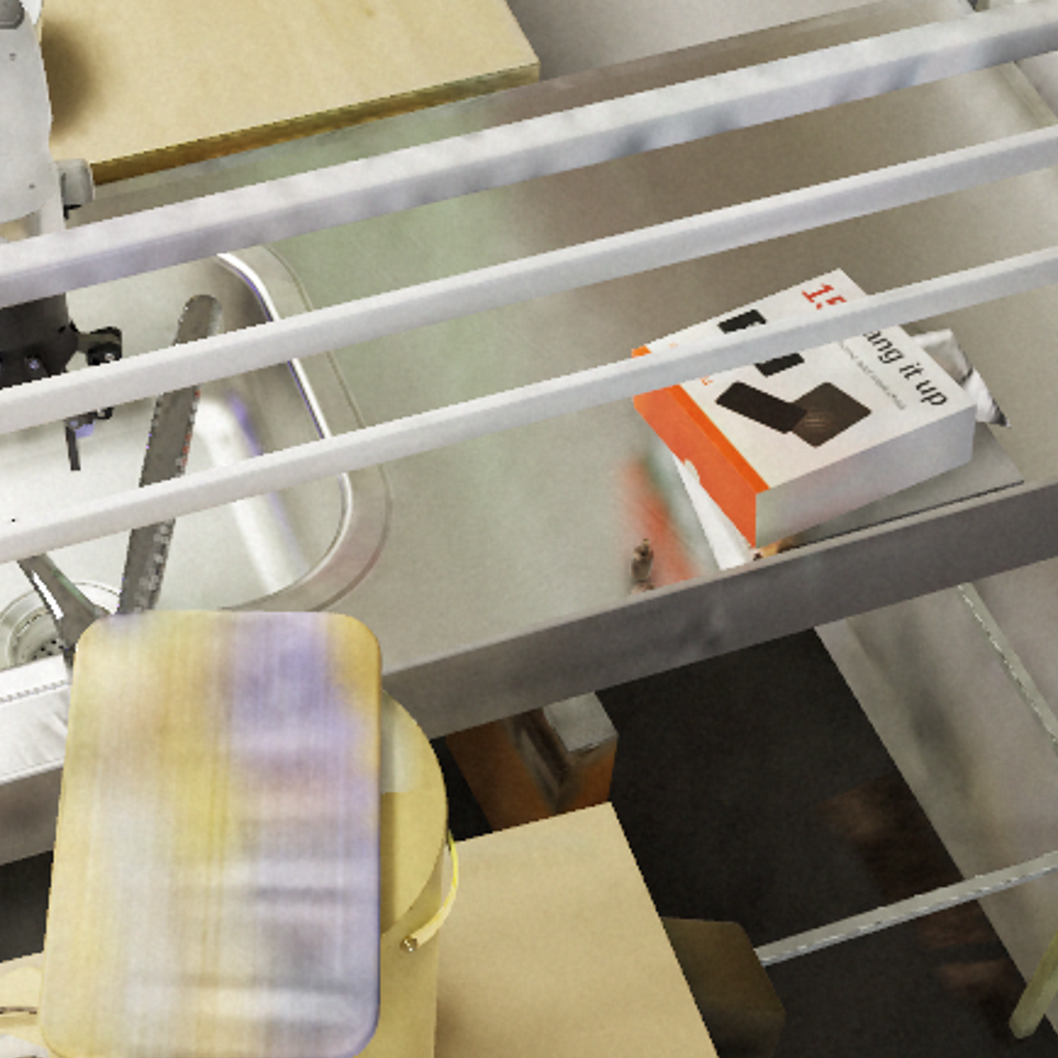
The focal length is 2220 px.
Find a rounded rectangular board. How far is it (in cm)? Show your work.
Position in the image: (269, 754)
Endpoints: (56, 837), (379, 840)
Apparent size = √((379 - 56)² + (840 - 837)²) = 323 px
Real size ≈ 14.9 cm
Distance = focal length × real size / apparent size = 2220 × 14.9 / 323 = 102.4 cm
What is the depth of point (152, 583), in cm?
140.3
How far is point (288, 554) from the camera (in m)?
1.66
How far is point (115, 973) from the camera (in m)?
0.98
